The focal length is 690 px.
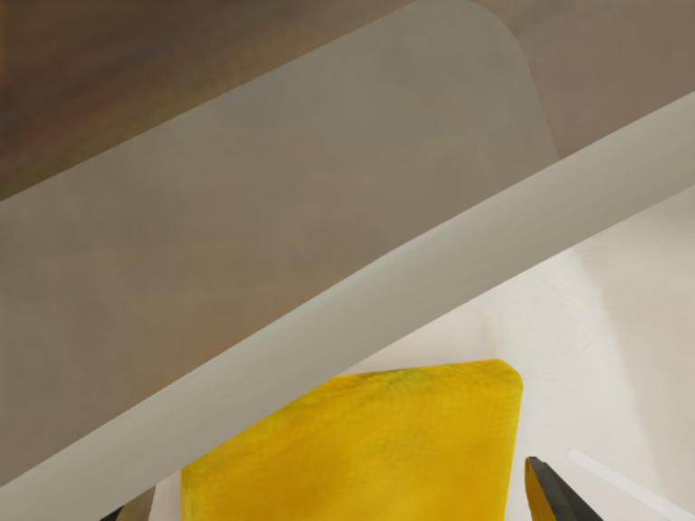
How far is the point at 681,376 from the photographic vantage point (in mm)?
198

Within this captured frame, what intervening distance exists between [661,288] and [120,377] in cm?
14.2

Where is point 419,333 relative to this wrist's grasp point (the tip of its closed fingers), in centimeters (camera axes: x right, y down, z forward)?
(2.1, -2.3, 3.2)

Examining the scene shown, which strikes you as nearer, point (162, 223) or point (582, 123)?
point (162, 223)

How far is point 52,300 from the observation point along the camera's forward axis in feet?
0.527

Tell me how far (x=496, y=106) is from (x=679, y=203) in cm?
6.7

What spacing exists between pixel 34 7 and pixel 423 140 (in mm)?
132

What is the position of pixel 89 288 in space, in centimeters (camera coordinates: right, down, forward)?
(-6.1, 0.7, 16.4)

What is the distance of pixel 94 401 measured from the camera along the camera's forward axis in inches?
6.62

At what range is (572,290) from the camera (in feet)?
0.660

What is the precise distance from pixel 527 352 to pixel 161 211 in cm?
10.8

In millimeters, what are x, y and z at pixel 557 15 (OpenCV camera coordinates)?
(57, -66, 187)

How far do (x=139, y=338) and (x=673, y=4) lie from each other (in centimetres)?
15.1

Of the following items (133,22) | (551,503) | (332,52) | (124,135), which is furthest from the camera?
(332,52)

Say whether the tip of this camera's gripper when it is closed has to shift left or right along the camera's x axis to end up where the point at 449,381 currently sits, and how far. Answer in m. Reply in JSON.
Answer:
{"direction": "right", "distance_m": 0.024}

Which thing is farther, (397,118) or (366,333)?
(397,118)

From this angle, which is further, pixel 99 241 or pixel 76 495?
pixel 99 241

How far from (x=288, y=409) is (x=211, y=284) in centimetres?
5.0

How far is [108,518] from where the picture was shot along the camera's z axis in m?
0.119

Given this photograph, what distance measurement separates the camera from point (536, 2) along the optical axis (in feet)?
0.614

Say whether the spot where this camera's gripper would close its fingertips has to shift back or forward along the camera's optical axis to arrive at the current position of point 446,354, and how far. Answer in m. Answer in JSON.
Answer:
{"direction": "forward", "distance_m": 0.037}

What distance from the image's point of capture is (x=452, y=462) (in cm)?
15.6

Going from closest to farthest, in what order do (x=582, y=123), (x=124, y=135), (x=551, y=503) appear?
1. (x=551, y=503)
2. (x=124, y=135)
3. (x=582, y=123)

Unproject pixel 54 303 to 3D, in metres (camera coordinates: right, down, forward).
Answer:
(-0.068, 0.010, 0.161)

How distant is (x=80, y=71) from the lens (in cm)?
10.1

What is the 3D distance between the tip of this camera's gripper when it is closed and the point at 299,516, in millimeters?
15

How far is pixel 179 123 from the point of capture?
0.545 feet
